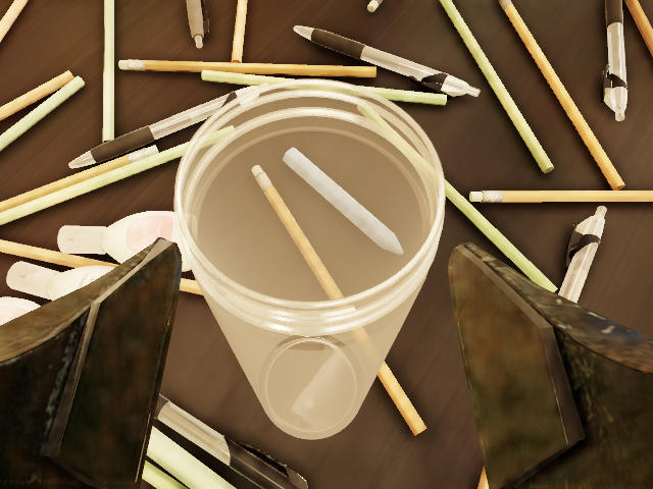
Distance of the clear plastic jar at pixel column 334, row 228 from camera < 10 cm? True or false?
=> False
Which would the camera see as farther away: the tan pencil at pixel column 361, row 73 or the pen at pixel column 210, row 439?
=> The tan pencil
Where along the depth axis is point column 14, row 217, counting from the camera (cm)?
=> About 31.7 cm
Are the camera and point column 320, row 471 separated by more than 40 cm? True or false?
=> False
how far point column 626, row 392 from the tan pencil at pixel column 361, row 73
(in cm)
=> About 33.3 cm
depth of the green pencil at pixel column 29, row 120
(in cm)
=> About 34.9 cm
